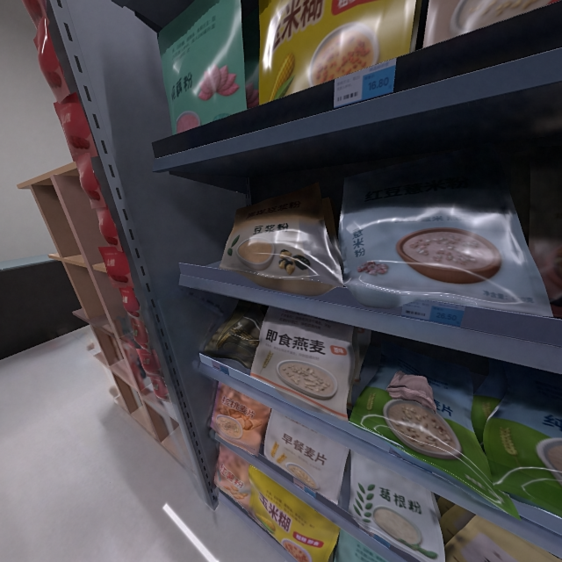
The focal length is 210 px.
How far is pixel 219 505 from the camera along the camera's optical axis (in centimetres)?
97.1

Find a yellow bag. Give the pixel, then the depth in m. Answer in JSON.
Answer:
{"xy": [279, 513], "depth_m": 0.709}

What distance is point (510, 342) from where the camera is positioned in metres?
0.28

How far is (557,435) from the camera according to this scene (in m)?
0.37

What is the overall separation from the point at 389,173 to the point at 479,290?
28.2 cm

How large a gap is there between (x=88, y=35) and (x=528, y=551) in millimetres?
1306

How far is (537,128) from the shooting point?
1.192ft

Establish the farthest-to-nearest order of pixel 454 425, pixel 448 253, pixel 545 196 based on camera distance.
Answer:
pixel 454 425
pixel 545 196
pixel 448 253

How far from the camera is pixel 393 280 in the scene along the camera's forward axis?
331 millimetres

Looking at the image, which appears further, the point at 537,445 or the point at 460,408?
the point at 460,408

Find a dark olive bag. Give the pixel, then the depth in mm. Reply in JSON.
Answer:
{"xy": [245, 342], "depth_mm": 629}

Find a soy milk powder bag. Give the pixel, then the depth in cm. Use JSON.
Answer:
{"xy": [282, 228], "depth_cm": 47.2}

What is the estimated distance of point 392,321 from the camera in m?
0.35

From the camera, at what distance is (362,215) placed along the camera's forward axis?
398 millimetres

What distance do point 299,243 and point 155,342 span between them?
1.837ft

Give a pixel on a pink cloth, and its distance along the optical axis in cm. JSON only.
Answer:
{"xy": [416, 384], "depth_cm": 49.0}

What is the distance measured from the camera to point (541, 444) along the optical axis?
367 mm

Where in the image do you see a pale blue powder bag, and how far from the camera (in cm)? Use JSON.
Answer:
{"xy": [432, 241], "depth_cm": 32.7}

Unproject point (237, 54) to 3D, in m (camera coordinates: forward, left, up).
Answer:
(0.383, 0.078, 0.409)

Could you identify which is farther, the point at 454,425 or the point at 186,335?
the point at 186,335

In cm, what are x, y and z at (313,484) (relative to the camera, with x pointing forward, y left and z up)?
(62.7, -9.5, -60.0)

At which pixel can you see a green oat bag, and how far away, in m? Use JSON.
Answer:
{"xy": [442, 451], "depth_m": 0.391}

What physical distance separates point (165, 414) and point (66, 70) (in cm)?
135.9
